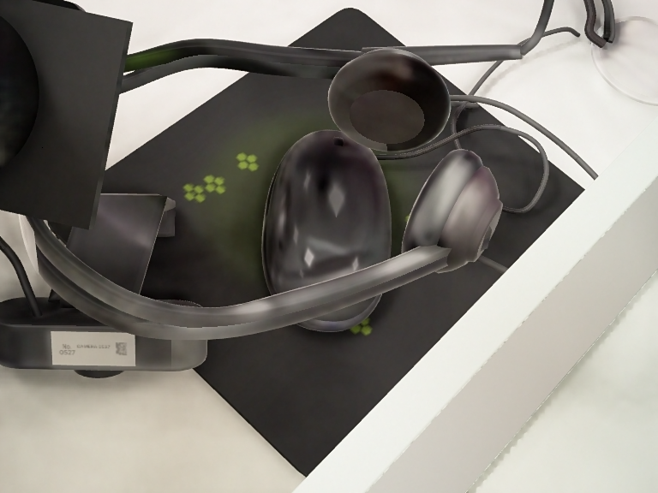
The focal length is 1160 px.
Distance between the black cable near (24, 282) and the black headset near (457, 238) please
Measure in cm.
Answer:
18.4 cm or so.
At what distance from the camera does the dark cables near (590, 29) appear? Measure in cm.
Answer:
Close to 65.5 cm.
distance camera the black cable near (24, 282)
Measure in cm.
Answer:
It's roughly 48.2 cm from the lens.
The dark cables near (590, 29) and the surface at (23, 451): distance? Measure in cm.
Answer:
roughly 38.7 cm
